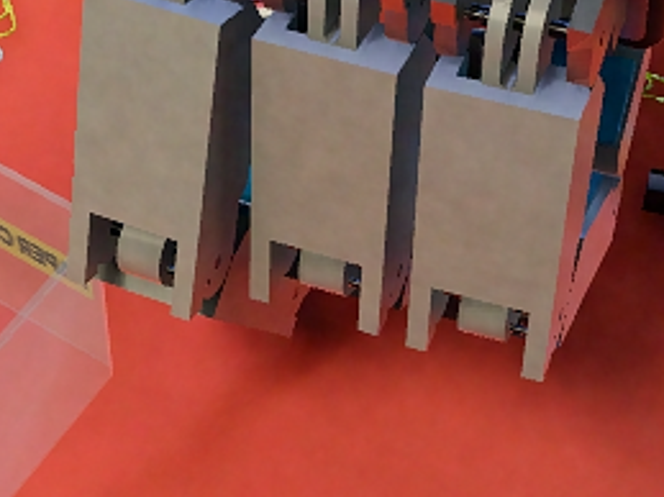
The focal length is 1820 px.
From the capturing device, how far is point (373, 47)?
0.310 meters

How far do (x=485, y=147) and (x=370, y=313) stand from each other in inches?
1.93

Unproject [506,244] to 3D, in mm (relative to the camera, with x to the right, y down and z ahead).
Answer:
(30, -1, 318)

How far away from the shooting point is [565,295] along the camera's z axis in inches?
13.31

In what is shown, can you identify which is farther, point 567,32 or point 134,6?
point 134,6

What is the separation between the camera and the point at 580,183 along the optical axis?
0.319m

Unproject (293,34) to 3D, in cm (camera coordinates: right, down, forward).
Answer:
(-0.7, -3.7, 31.2)

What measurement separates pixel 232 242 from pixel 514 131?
7.0cm

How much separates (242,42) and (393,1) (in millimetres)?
36

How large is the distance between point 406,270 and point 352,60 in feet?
0.193

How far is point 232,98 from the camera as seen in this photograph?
0.325m

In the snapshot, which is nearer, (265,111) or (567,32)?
(567,32)

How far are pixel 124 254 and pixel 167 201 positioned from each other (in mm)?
19

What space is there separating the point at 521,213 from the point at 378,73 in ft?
0.115

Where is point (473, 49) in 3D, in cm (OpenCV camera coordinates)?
(2.3, -3.3, 30.3)

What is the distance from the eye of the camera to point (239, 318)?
0.367m

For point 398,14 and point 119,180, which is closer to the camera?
point 398,14

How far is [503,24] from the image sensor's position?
295 millimetres

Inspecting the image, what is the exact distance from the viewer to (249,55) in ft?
1.073

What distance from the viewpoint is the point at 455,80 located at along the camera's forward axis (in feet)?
0.995

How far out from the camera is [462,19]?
0.981 ft
